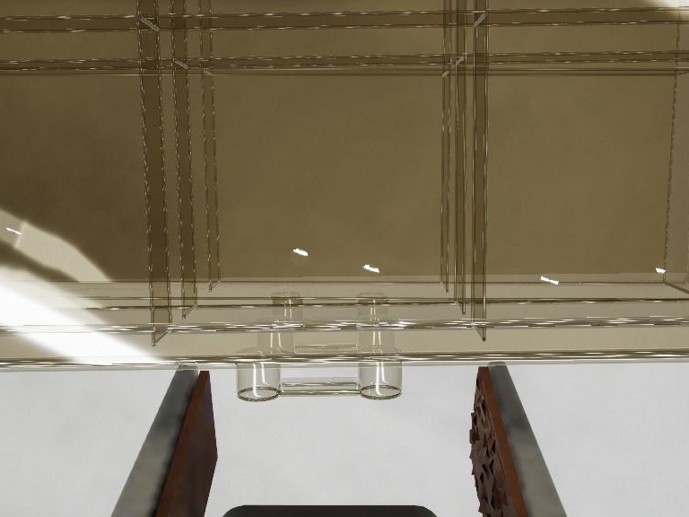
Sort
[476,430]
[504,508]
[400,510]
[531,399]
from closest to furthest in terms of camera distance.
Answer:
[400,510] → [504,508] → [476,430] → [531,399]

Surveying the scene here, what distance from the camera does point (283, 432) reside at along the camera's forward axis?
25.8 centimetres

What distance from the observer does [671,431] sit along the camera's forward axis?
25.7 centimetres

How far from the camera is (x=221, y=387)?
25.7cm

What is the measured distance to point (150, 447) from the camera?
0.480ft

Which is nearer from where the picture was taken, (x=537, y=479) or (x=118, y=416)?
(x=537, y=479)

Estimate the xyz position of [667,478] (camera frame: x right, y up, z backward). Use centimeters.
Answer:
(10.7, -7.3, -25.9)

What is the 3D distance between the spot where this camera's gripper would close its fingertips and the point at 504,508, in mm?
50

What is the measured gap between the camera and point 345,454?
0.850 feet

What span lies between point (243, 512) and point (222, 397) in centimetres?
17.9

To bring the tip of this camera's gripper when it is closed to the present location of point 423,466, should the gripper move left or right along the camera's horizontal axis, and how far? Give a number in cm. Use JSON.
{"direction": "right", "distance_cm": 2.7}

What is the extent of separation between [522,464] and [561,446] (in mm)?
125

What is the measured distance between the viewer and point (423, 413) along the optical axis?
0.843ft

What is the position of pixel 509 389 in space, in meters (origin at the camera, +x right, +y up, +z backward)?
(0.034, -0.027, -0.162)

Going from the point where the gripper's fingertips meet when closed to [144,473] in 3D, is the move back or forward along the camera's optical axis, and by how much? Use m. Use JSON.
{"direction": "back", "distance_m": 0.037}

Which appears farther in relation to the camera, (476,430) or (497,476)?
(476,430)

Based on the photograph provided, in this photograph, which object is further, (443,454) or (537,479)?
(443,454)

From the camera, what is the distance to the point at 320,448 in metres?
0.259

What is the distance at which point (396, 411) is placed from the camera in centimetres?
25.7

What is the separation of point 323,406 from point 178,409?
105mm

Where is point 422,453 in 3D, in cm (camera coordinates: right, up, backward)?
(2.6, -6.4, -25.9)

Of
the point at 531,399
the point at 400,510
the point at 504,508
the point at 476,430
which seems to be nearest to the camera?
the point at 400,510

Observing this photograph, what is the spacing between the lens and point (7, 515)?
0.263 metres

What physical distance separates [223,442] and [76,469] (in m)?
0.050

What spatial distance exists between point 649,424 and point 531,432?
0.127 meters

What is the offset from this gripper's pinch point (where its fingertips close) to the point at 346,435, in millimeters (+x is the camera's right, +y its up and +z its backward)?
(1, -24, -81)

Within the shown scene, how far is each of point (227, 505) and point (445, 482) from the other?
73 mm
